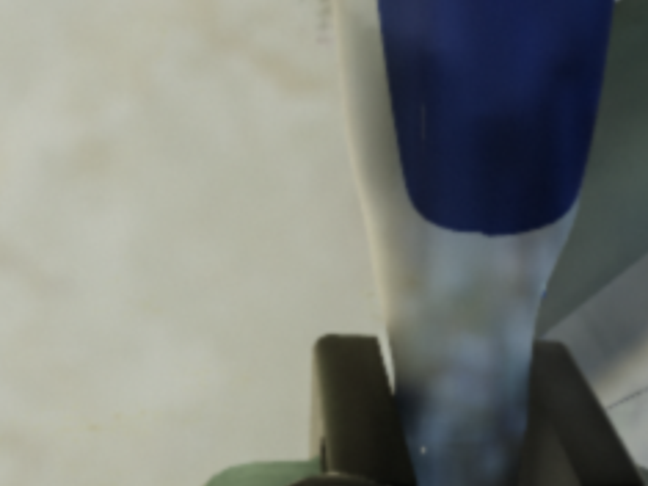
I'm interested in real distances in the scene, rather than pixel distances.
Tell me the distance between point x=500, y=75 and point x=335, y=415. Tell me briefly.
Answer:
~0.035 meters
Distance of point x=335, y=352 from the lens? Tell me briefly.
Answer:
That's 0.161 meters.
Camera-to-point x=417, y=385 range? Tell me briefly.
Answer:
The depth is 0.153 meters.
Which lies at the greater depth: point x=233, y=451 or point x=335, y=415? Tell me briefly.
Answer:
point x=233, y=451
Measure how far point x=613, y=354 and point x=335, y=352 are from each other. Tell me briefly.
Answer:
0.221 meters
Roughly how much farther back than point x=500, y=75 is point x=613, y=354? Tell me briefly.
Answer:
Just about 0.234 meters.
